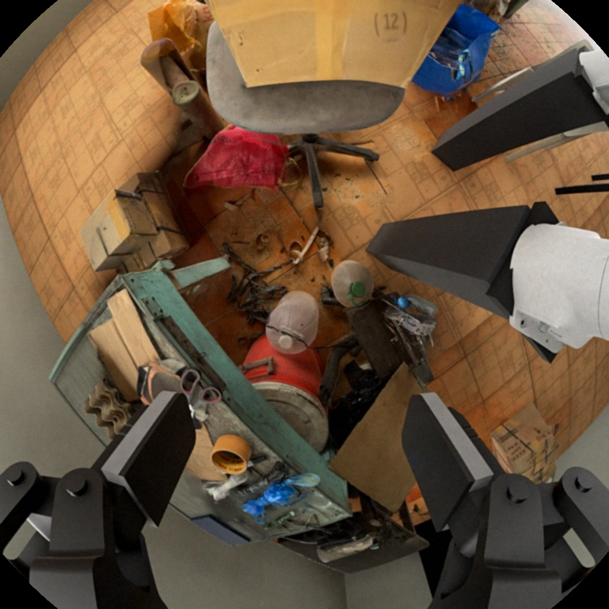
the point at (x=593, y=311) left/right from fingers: right by 295 mm
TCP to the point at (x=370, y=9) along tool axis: 210 mm
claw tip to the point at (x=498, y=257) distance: 368 mm
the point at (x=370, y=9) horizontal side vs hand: right
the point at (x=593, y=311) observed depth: 161 mm
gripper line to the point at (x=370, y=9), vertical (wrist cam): up by 363 mm
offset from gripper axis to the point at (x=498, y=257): right by 271 mm, up by 38 mm
